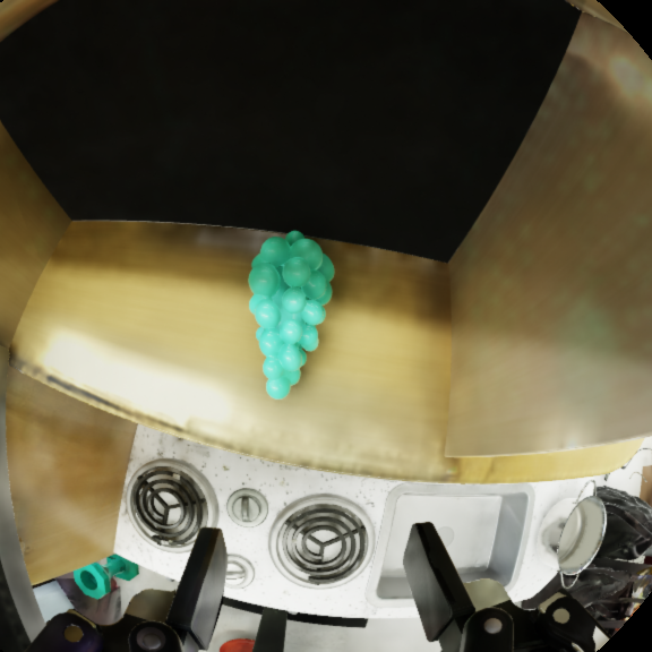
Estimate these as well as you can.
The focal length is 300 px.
After a 140 millimeters push forward along its pointing axis, is the end effector still shy of the green grape toy at x=291, y=279? Reply YES or NO. NO
Report the horizontal and vertical correction that brings the gripper in line with the green grape toy at x=291, y=279. Measure in mm. Number only. Use signs: + is left and up. (+9, +84)
How far should the hand move laterally to line up with pixel x=223, y=17 in mm? Number only. Positive means left. +34
Is pixel x=525, y=125 positioned less than 300 millimeters from the arm's fingertips? Reply YES or NO. YES
What distance is pixel x=293, y=36 from the robot's fingertips in mm? Number only. 178
